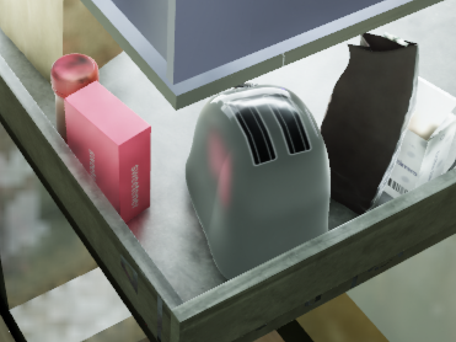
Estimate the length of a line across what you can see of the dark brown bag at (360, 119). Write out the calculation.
Actual size ≈ 11.0 cm
Edges: (327, 108), (405, 134)
Apparent size = √((405 - 327)² + (134 - 108)²) = 82 px
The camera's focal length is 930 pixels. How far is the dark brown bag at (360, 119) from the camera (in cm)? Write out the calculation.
Depth = focal length · actual size / apparent size = 930 · 11.0 / 82 = 124.8 cm
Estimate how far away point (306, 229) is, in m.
1.23
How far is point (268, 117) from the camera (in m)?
1.24
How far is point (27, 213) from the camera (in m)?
1.95
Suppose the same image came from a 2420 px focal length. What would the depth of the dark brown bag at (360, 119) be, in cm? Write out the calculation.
Depth = focal length · actual size / apparent size = 2420 · 11.0 / 82 = 324.6 cm
